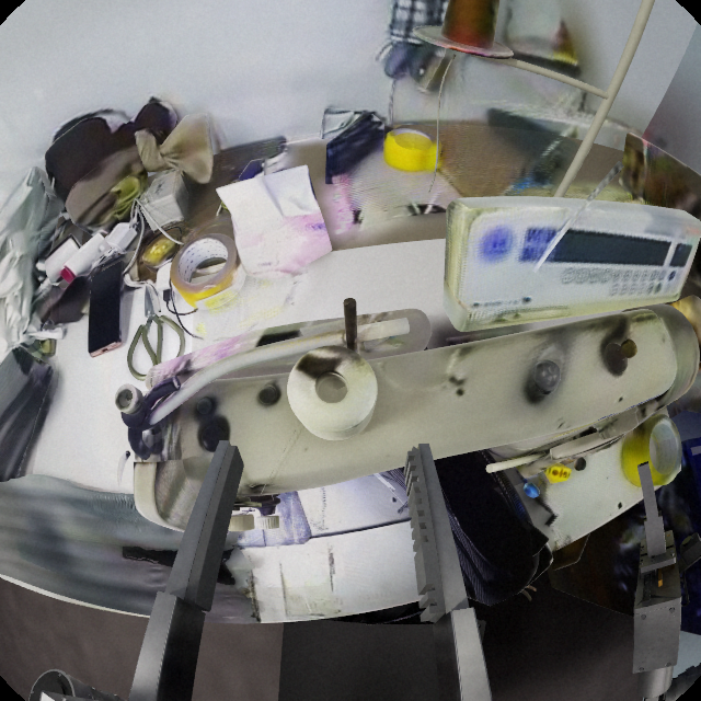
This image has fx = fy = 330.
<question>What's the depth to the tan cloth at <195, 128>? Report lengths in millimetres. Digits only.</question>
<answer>503</answer>
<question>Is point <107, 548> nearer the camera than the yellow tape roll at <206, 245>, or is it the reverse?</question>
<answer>point <107, 548></answer>
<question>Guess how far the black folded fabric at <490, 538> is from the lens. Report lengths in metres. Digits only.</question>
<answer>0.282</answer>
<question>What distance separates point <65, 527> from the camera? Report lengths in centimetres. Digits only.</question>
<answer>30.6</answer>
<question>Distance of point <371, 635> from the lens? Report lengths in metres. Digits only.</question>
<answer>0.578</answer>
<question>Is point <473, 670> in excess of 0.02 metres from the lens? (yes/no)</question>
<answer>yes</answer>
